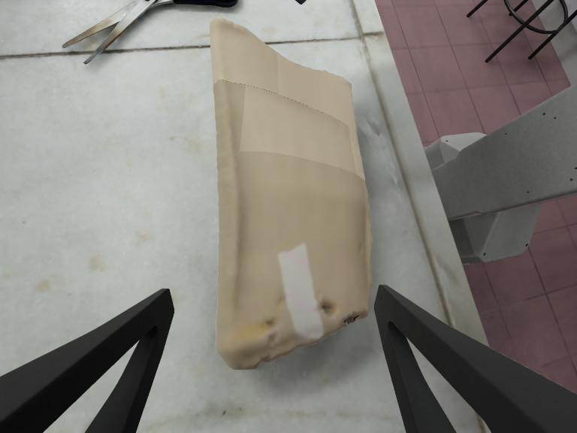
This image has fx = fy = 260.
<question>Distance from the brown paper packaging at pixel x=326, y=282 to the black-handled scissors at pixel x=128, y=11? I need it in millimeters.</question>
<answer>319 mm.</answer>
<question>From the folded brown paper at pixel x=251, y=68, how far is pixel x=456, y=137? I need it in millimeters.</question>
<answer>1056 mm.</answer>
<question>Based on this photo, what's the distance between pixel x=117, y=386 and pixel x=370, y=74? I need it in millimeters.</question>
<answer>337 mm.</answer>
